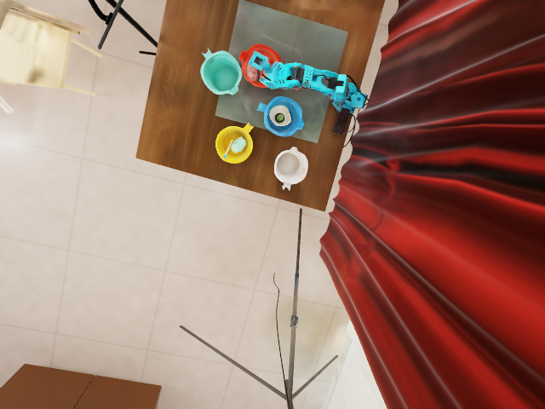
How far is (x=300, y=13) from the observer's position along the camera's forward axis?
1.060 m

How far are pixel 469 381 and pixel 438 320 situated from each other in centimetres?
16.7

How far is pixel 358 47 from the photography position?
110.0cm

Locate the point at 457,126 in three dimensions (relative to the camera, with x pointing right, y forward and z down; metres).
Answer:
(0.575, 0.937, -0.242)

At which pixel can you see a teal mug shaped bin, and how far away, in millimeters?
[217, 64], 1036 millimeters

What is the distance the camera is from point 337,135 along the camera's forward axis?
3.812 ft

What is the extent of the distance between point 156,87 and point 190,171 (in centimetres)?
31.7

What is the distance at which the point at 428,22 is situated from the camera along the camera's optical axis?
4.218ft

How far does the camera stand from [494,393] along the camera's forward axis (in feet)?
2.140

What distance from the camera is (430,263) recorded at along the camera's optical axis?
3.081ft

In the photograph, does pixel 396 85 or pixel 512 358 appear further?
pixel 396 85

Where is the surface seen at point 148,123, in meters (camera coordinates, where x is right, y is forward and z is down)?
(-0.451, 1.098, -0.293)

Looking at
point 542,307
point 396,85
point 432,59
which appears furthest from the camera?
point 396,85

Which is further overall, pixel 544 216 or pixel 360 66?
pixel 360 66

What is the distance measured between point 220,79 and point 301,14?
36.4 cm

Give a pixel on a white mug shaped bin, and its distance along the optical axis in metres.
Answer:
(289, 169), 1.171 metres

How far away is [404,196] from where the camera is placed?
1.186m

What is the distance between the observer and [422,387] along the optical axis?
84.8 cm

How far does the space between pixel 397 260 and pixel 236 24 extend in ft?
3.359

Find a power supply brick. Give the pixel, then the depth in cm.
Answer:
(337, 126), 112.4 cm
